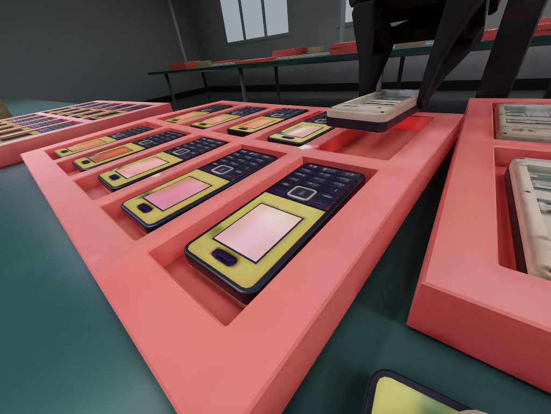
Order the spot at pixel (303, 392) and the spot at pixel (51, 120) by distance to the camera: which is closest?

the spot at pixel (303, 392)

Calculate the distance from the spot at pixel (303, 392) to the spot at pixel (430, 58).

23.4 cm

Straight-line distance, the spot at pixel (500, 200) to the spot at pixel (458, 374)?

10.8 cm

camera distance: the spot at pixel (458, 374) less than the spot at pixel (430, 58)? Reply YES or NO.

YES

Compute the depth of the spot at pixel (500, 200) in camera coordinates.

13.9 cm

Quick one: depth of the spot at pixel (529, 140)?

17.7 cm

